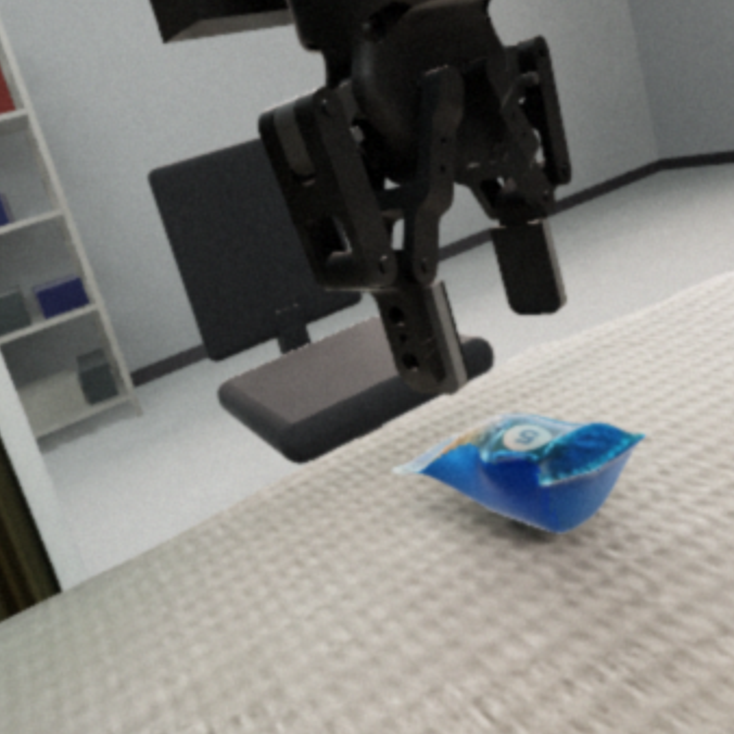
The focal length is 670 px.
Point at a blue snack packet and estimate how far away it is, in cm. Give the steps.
Pixel: (517, 476)
Opposite edges: (501, 514), (528, 414)
Span in the image = √((528 - 501)² + (514 - 414)²) = 104 px
True span ≈ 3.9 cm
Depth = focal length × true span / span in the image = 670 × 3.9 / 104 = 25.1 cm
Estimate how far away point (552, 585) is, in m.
0.224
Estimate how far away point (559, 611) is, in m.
0.213
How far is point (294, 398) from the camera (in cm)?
119.9
